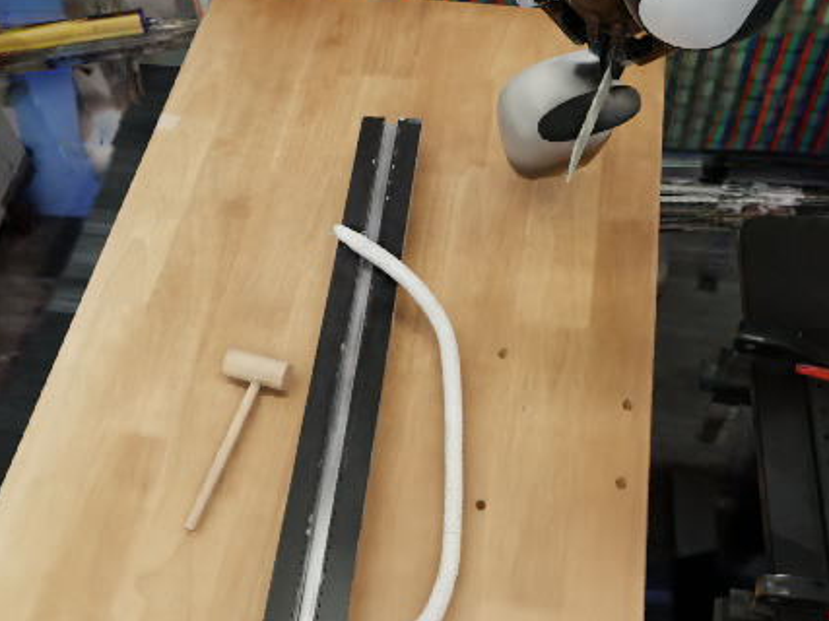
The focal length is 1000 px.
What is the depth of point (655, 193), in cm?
112.2
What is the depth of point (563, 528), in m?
0.900
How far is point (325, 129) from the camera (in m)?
1.186
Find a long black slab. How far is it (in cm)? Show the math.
Pixel: (331, 528)
Edge pixels: (281, 525), (360, 541)
Span in pixels = √((360 - 281)² + (541 - 525)²) = 81 px
Physical span ≈ 6.9 cm
Depth = focal length × physical span / span in pixels = 1000 × 6.9 / 81 = 85.2 cm
